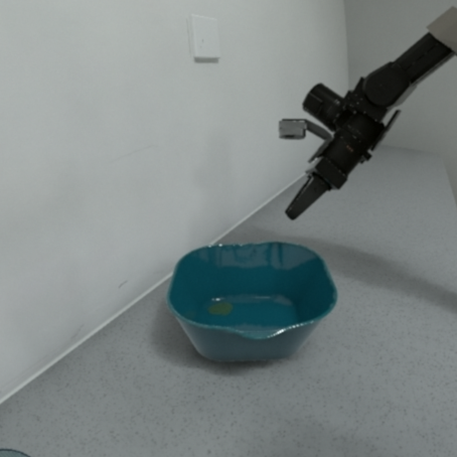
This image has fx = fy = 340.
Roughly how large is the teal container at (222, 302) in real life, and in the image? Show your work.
Real span: about 21.7 cm
Edge pixels: (167, 303), (337, 299)
Span in the image = sqrt((337 - 167)^2 + (303 - 299)^2) = 170 px
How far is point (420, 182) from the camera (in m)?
1.04
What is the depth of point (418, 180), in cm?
105.8
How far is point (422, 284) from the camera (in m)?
0.53
